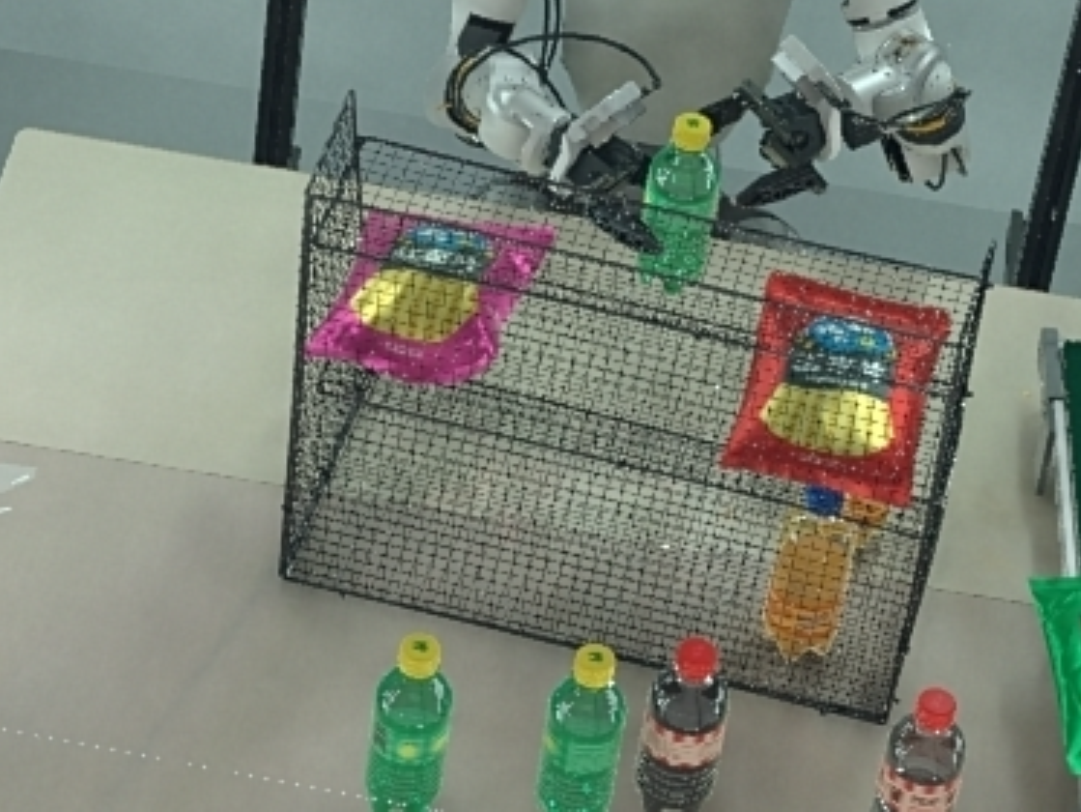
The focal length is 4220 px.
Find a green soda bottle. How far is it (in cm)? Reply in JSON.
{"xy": [581, 784], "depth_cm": 313.5}
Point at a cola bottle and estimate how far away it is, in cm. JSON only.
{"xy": [662, 775], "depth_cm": 316.0}
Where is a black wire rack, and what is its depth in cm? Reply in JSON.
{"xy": [337, 198], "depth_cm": 309.0}
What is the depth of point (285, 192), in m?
3.716
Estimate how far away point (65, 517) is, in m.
3.352
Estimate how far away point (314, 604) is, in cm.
331.9
